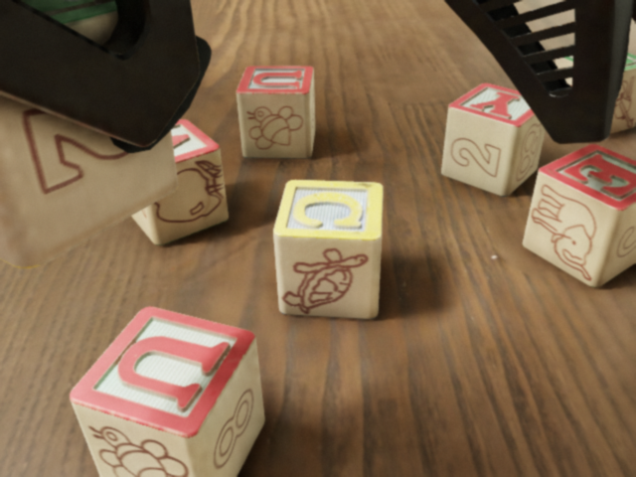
Measured from the camera, the block @ (324, 251) is 17.1 centimeters away.
From the lens, the spot at (190, 212) is about 21.6 centimeters away.
The distance from the camera to the spot at (597, 85) is 15.0 centimeters.
The distance separating the spot at (34, 45) and the spot at (62, 422) is roughly 11.9 centimeters.
Taking depth into account, the spot at (255, 143) and the block @ (324, 251) are 10.5 centimeters apart.
The distance of the spot at (597, 85) from the spot at (190, 212) is about 13.4 centimeters.
Comparing how far the spot at (34, 45) and the spot at (178, 141) are from the camera, the farther is the spot at (178, 141).
The picture puts the spot at (78, 98) at a depth of 7.3 centimeters.
